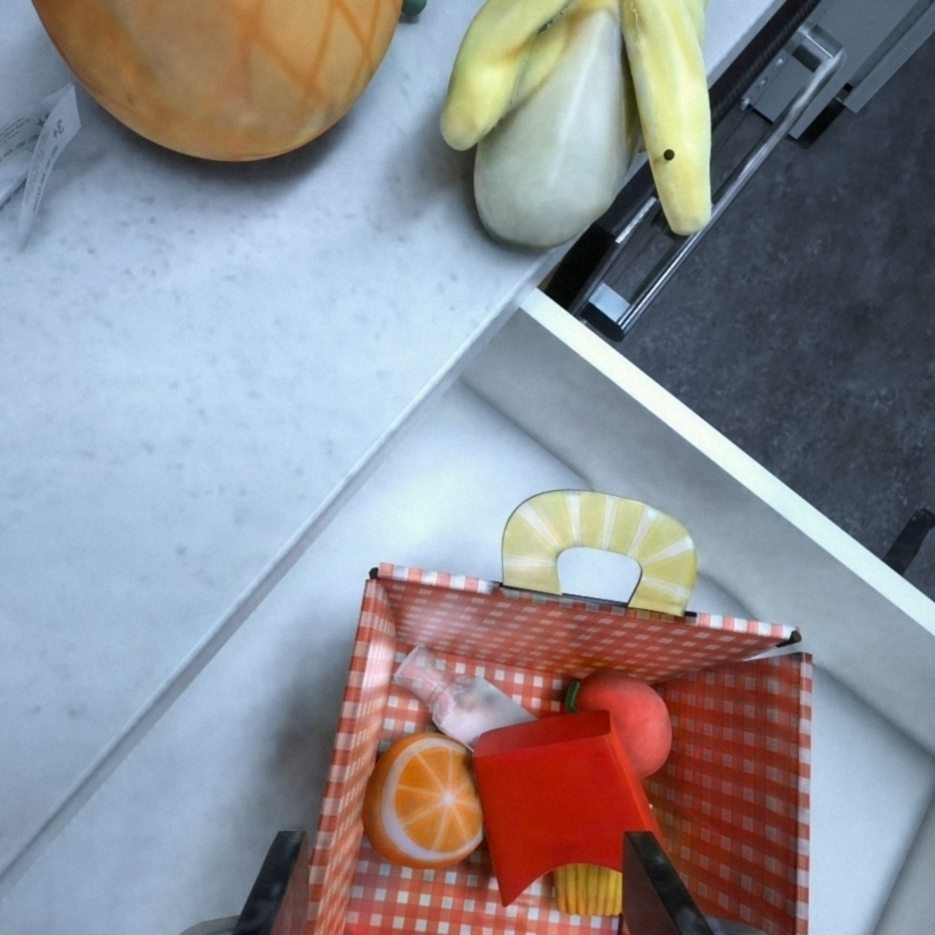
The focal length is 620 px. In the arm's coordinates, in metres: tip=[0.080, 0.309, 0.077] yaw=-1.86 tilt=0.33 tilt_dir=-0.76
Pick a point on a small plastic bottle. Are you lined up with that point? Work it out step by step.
Small plastic bottle: pixel (433, 685)
Going straight down, the gripper lands at: (408, 765)
Gap right in the image ~ 0.012 m
Gap up in the image ~ 0.032 m
Image right, in the arm's axes = (cos(yaw), sin(yaw)) = (cos(-1.86), sin(-1.86)) = (-0.285, -0.958)
Image up, in the arm's axes = (-sin(yaw), cos(yaw)) = (0.958, -0.285)
Move = gap right * image right + gap up * image up = 0.012 * (-0.285, -0.958) + 0.032 * (0.958, -0.285) = (0.027, -0.021) m
New position = tip + move = (0.080, 0.309) + (0.027, -0.021) = (0.107, 0.288) m
Distance to move = sqrt(0.027**2 + (-0.021)**2) = 0.034 m
Lined up (within 0.02 m)? 0.034 >= 0.02, so no
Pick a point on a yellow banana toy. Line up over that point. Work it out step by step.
Yellow banana toy: pixel (517, 94)
Going straight down, the gripper lands at: (408, 765)
Gap right in the image ~ 0.010 m
Gap up in the image ~ 0.196 m
Image right, in the arm's axes = (cos(yaw), sin(yaw)) = (cos(-1.86), sin(-1.86)) = (-0.285, -0.958)
Image up, in the arm's axes = (-sin(yaw), cos(yaw)) = (0.958, -0.285)
Move = gap right * image right + gap up * image up = 0.010 * (-0.285, -0.958) + 0.196 * (0.958, -0.285) = (0.185, -0.065) m
New position = tip + move = (0.080, 0.309) + (0.185, -0.065) = (0.265, 0.244) m
Distance to move = sqrt(0.185**2 + (-0.065)**2) = 0.196 m
Lined up before the move (within 0.02 m)? 0.196 >= 0.02, so no
